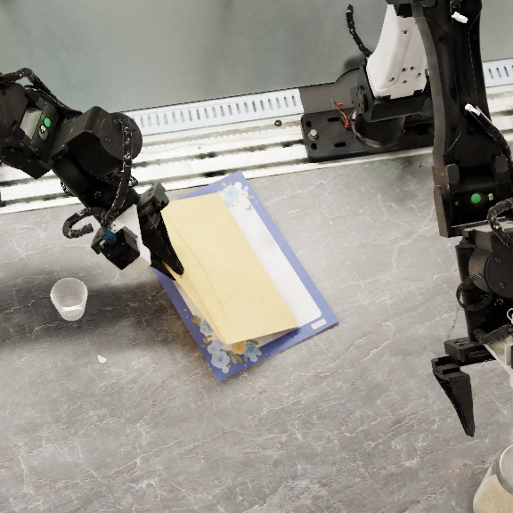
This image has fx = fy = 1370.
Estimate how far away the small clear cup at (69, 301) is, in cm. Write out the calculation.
True size ≈ 5.4 cm
Endpoints: (69, 277), (69, 320)
Size in pixels = 320 − 277 = 43 px
Distance from the camera = focal length × true size / size in pixels = 1370 × 5.4 / 43 = 172.0 cm
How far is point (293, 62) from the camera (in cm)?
189.3
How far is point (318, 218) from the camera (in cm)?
178.2
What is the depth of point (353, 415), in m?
1.65
